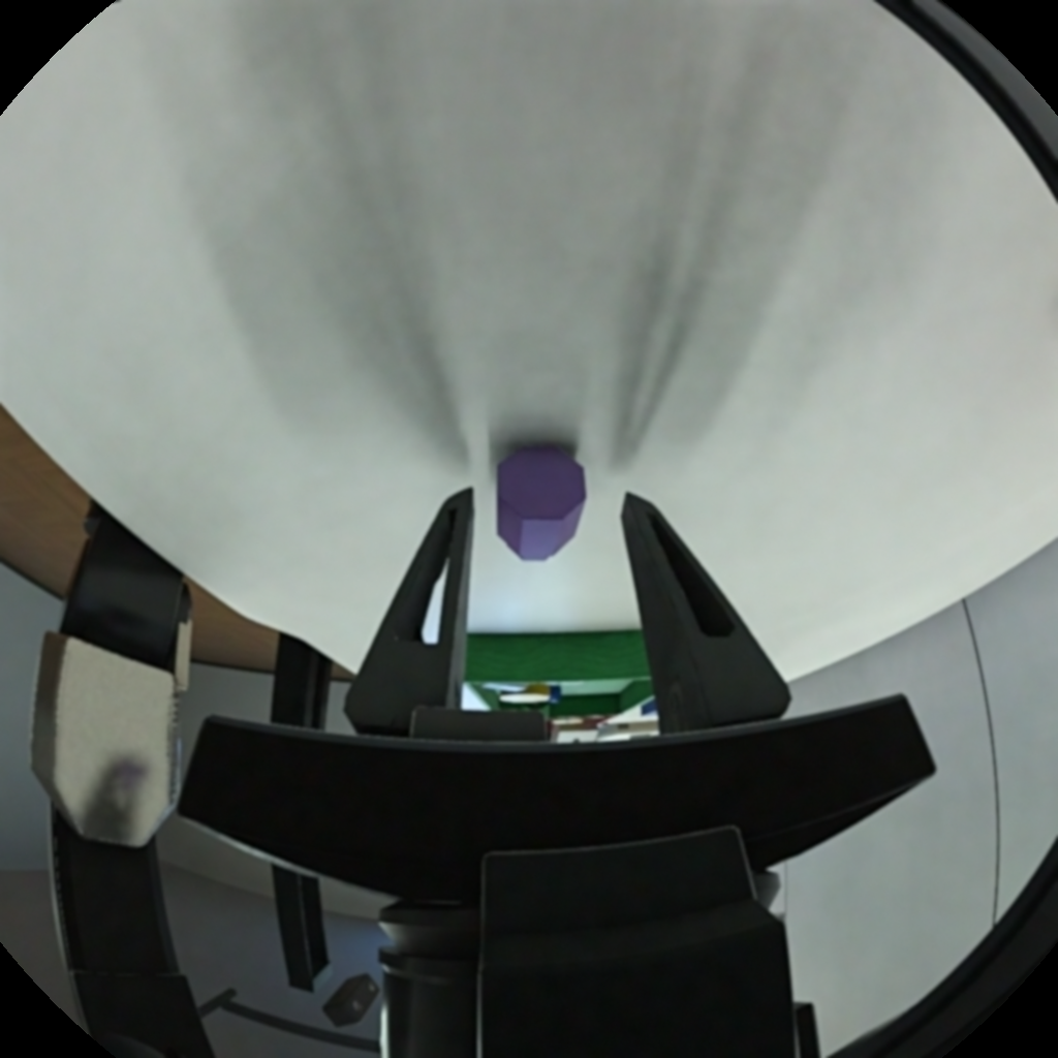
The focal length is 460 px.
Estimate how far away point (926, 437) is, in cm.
11.2
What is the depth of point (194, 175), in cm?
4.9
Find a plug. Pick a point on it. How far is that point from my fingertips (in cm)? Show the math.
Where the fingertips would meet: pixel (551, 507), depth ≈ 12.5 cm
Plug: pixel (552, 495), depth ≈ 11.6 cm
Ahead = object depth − fingertip depth = 11.6 − 12.5 = -0.9 cm
Right of the fingertips ≈ 0.0 cm
Down from the fingertips ≈ -0.3 cm
Distance = √(ahead² + right² + down²) = √((-0.9)² + 0.0² + (-0.3)²) = 0.9 cm
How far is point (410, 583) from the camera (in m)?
0.092
